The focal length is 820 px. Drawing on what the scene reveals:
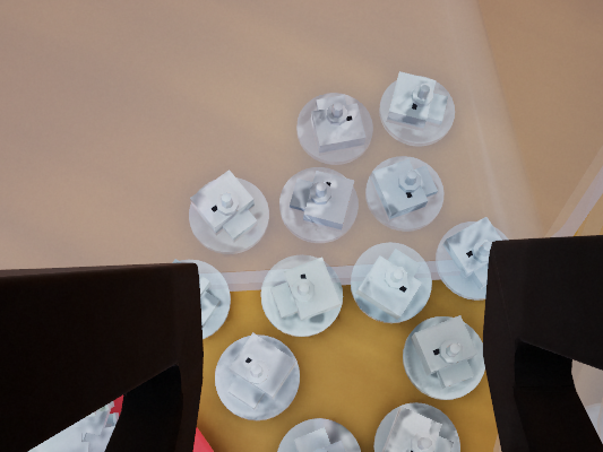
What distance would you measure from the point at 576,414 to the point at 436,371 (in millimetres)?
236

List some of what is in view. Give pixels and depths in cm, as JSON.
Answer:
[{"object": "white disc assembly", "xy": [249, 376], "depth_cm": 30.0}]

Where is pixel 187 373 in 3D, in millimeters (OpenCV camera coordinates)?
(-12, 16, 87)

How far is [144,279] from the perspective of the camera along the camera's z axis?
0.222 ft

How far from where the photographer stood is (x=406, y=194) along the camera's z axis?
32.5cm

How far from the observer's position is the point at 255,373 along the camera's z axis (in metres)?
0.29

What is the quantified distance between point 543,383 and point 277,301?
0.780 ft

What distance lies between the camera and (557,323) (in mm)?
67

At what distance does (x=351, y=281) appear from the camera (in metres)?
0.32

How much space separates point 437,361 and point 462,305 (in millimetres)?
31

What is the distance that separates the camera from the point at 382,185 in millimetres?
327

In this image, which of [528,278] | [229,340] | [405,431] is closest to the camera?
[528,278]

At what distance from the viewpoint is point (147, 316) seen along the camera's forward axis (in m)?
0.07

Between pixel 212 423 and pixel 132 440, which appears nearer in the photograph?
pixel 132 440

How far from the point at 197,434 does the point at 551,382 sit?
22.3 centimetres

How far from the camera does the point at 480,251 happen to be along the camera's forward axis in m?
0.31

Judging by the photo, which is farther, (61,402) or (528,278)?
(528,278)

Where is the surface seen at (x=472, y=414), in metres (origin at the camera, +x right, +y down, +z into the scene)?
(0.066, 0.073, 0.314)
